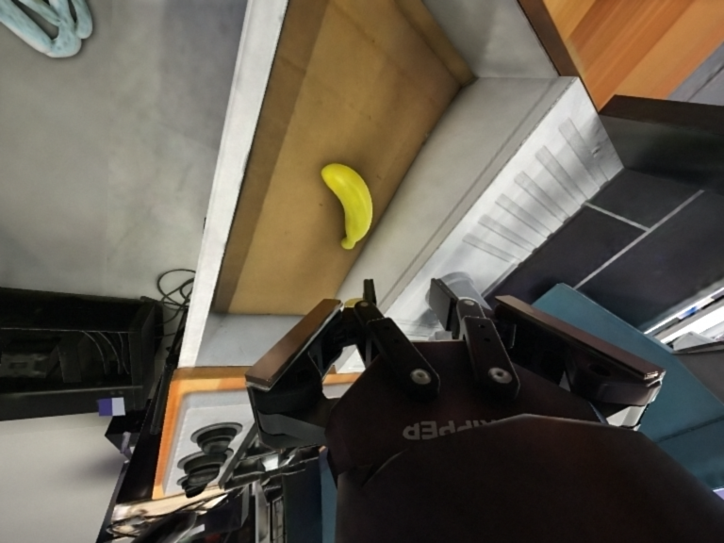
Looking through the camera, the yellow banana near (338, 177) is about 19.4 centimetres away.
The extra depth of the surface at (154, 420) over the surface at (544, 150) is 17.9 centimetres.
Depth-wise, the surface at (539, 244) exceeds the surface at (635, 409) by 15.3 centimetres.
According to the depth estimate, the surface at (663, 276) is 16.2 centimetres from the camera.
